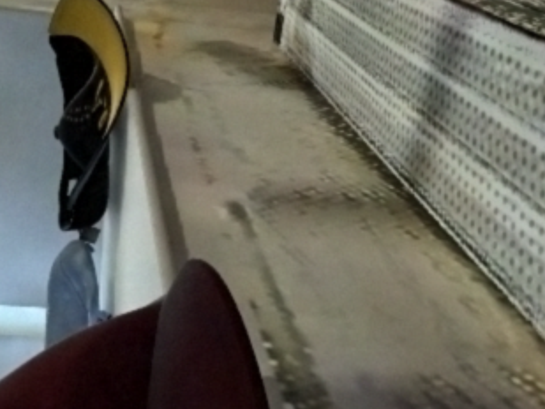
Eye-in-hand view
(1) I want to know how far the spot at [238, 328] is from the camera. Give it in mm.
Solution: The spot at [238, 328] sits 159mm from the camera.
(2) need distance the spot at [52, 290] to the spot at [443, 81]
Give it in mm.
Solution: The spot at [52, 290] and the spot at [443, 81] sit about 438mm from each other.
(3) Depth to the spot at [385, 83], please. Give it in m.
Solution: The camera is separated from the spot at [385, 83] by 0.537m.
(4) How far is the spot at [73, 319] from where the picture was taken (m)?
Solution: Measured from the camera, the spot at [73, 319] is 0.699m away.
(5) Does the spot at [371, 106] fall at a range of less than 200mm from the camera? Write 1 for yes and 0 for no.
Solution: 0
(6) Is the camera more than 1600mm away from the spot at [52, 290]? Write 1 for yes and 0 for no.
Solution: 0
